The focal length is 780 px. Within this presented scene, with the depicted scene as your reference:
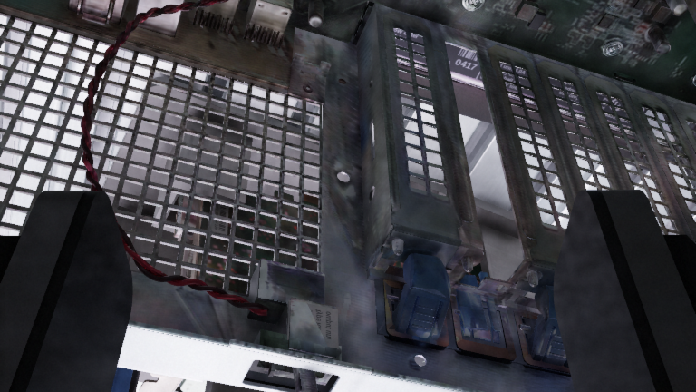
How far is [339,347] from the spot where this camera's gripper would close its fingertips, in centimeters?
8.5

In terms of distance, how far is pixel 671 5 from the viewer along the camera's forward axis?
0.887 feet

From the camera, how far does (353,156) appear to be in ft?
0.816

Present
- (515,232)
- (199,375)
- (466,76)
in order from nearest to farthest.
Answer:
(199,375), (466,76), (515,232)

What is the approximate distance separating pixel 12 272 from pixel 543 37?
0.243 meters

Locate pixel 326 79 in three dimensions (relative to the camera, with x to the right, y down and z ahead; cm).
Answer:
(-0.7, -4.1, 27.3)

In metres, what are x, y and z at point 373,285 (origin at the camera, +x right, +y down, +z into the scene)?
(0.007, 0.024, 0.214)

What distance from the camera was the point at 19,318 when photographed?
0.078 meters

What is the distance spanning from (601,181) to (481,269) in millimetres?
72

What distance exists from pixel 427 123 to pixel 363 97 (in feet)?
0.107

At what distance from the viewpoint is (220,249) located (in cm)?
29.9

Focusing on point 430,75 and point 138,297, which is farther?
point 430,75

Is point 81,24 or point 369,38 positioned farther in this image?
point 369,38

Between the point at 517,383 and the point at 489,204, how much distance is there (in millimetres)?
180

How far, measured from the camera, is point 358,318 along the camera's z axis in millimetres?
203

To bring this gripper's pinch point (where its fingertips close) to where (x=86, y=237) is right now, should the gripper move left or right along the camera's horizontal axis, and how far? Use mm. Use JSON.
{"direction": "left", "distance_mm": 29}

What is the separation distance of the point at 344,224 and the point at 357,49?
9.1cm

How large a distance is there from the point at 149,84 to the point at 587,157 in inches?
5.65

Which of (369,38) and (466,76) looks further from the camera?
(466,76)

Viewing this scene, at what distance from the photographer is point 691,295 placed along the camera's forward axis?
0.280 feet

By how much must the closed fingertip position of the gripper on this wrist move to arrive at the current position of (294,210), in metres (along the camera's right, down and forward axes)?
(-0.022, -0.001, 0.236)

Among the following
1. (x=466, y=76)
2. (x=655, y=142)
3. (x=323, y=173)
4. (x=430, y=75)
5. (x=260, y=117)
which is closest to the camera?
(x=323, y=173)

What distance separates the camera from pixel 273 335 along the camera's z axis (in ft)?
0.575

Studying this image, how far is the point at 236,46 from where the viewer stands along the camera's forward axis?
26.4 centimetres

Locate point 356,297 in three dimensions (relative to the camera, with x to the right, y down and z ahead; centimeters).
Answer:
(0.2, 2.7, 20.8)

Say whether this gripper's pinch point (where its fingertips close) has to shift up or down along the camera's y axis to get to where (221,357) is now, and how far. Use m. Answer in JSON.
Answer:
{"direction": "down", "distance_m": 0.028}

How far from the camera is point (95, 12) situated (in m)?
0.245
